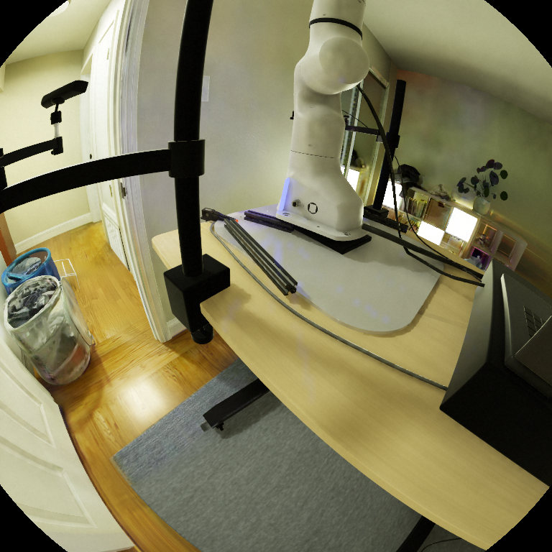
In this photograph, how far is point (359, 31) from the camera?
262 millimetres

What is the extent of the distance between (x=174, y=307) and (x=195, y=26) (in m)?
0.362

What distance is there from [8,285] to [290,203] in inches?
66.97

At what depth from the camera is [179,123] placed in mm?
195

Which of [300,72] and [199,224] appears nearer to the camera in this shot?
[199,224]

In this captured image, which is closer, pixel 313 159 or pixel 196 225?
pixel 196 225

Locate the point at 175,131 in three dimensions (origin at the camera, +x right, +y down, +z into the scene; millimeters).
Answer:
(-104, -150, 202)

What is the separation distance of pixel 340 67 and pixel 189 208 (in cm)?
32.6

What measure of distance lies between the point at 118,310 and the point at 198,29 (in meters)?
1.713

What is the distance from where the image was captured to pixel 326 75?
29.2 centimetres

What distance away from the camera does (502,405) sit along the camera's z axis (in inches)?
5.18

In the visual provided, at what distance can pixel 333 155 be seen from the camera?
42.9cm

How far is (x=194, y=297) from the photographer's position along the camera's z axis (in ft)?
0.980

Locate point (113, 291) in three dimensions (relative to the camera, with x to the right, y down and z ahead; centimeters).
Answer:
(-126.6, 12.1, 156.4)

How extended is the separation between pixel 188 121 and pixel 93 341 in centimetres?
155.4

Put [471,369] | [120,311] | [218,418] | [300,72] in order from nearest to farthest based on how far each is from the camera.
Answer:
[471,369], [300,72], [218,418], [120,311]

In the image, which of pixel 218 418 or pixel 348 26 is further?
pixel 218 418

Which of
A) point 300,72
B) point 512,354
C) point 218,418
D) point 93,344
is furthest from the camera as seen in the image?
point 93,344

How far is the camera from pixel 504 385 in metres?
0.130

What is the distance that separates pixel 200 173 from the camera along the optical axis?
0.234m

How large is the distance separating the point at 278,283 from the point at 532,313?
37.8 cm

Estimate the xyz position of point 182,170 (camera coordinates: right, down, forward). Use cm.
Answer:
(-9.8, -11.0, 21.9)

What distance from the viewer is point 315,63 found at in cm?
28.5
